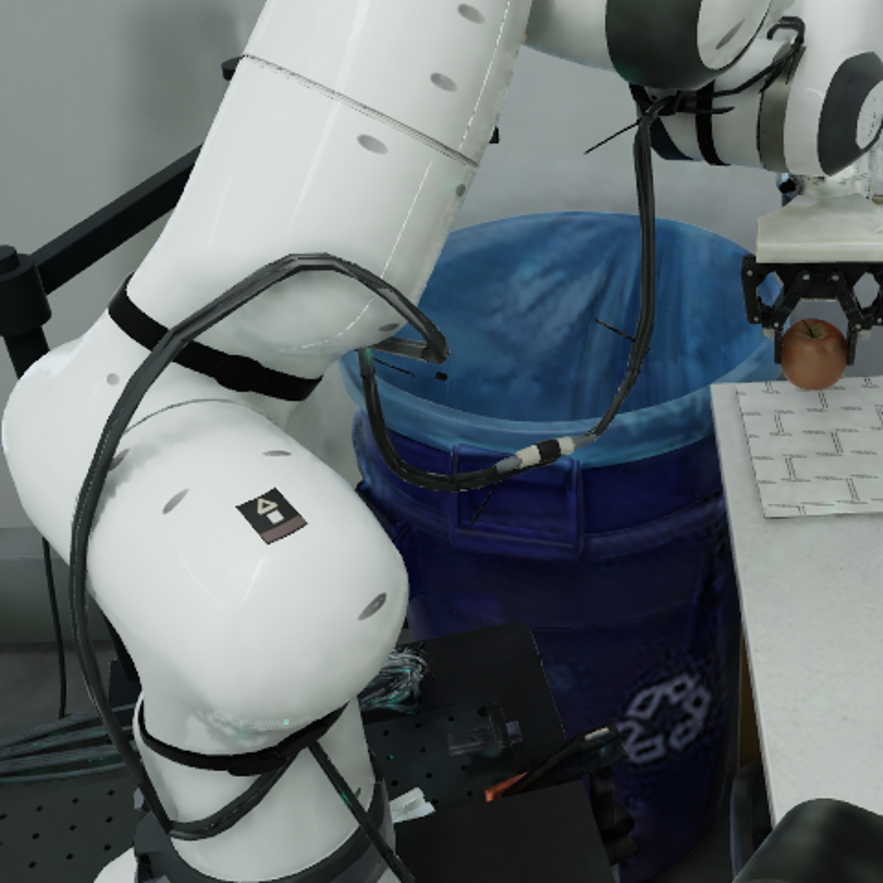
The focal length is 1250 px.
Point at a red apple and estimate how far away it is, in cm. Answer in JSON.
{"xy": [808, 339], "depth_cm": 115.0}
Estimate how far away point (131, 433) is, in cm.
53.1
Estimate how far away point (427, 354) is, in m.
0.509
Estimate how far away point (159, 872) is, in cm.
66.1
